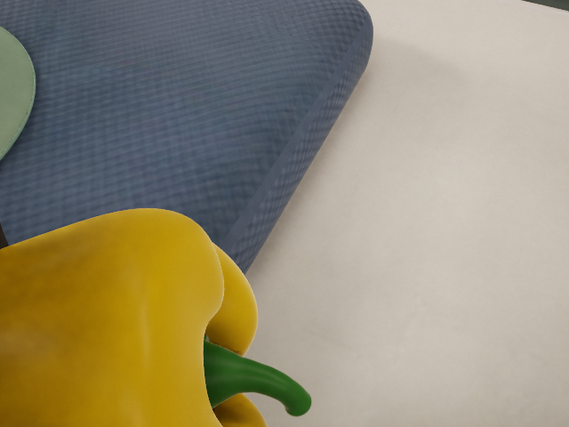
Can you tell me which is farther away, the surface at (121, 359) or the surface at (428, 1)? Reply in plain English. Of the surface at (121, 359) and the surface at (428, 1), the camera is farther from the surface at (428, 1).
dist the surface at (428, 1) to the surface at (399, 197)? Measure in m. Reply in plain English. The surface at (428, 1) and the surface at (399, 197) sit about 0.220 m from each other.
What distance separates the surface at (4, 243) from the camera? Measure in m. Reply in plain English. From the lens, the surface at (4, 243) is about 0.157 m away.
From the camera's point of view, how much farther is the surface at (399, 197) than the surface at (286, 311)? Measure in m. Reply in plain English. The depth of the surface at (399, 197) minus the depth of the surface at (286, 311) comes out to 0.049 m.
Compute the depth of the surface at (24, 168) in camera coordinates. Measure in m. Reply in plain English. In this image, the depth of the surface at (24, 168) is roughly 0.239 m.
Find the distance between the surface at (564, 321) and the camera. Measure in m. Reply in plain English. The range from the camera to the surface at (564, 321) is 0.256 m.
